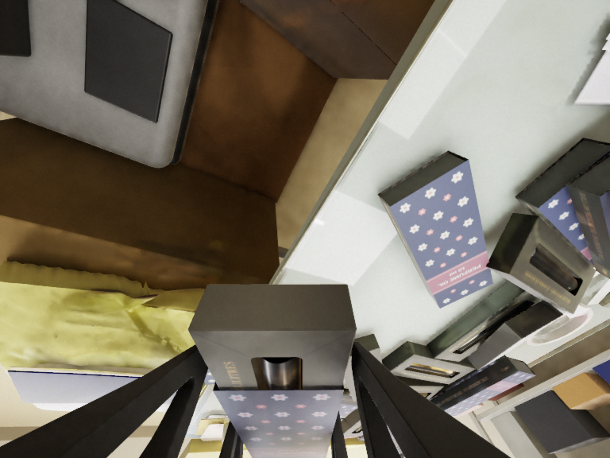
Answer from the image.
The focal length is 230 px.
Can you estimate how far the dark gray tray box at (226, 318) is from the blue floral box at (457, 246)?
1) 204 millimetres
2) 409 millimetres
1)
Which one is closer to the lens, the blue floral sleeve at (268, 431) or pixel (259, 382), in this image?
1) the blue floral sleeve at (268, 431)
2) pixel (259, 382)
2)
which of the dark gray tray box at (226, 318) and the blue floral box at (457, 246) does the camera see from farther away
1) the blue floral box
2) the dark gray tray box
1)
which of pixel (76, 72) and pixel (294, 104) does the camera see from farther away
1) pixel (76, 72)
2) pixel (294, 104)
2)
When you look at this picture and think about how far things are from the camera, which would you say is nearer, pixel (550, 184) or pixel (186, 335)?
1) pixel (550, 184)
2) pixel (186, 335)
1)
